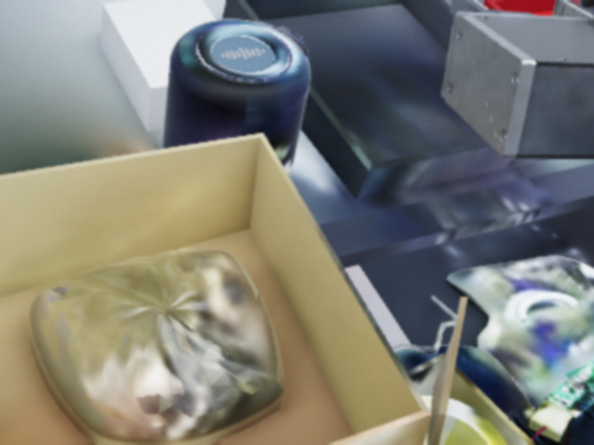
Q1. how far away is the spot at pixel (33, 135) from the camera in this shot
A1. Approx. 907 millimeters

Q2. the spot at pixel (2, 13) vs the spot at pixel (436, 271), which is further away
A2. The spot at pixel (2, 13)

Q3. Depth reading at the spot at pixel (337, 37)?
A3. Approx. 1090 millimeters

Q4. The spot at pixel (2, 13) and the spot at pixel (588, 244): distance?
A4. Approx. 627 millimeters

Q5. If I'm looking through this camera, how far away is the spot at pixel (588, 244)?
A5. Approx. 920 millimeters

